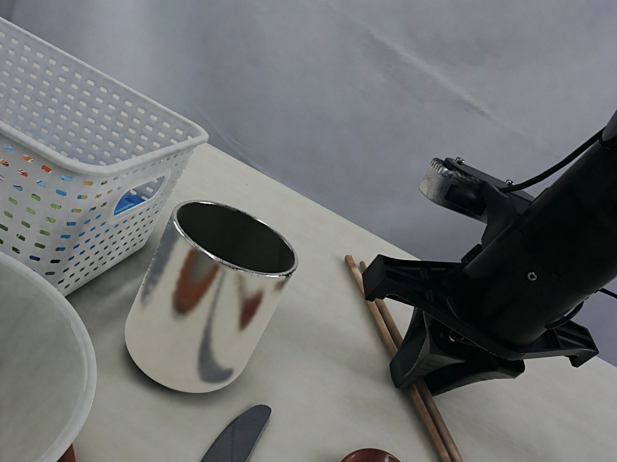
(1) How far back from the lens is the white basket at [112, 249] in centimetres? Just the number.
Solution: 33.7
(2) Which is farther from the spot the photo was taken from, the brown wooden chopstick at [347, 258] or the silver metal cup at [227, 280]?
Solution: brown wooden chopstick
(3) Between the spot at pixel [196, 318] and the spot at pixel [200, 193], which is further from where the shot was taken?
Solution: spot at pixel [200, 193]
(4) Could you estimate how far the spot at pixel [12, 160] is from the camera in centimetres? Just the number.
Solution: 25.8
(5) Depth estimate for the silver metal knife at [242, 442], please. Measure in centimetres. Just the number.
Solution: 27.6
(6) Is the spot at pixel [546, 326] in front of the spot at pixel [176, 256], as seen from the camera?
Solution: No.
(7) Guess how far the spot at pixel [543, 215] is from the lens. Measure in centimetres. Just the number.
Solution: 29.6
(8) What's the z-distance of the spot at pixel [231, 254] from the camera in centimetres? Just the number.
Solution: 32.0
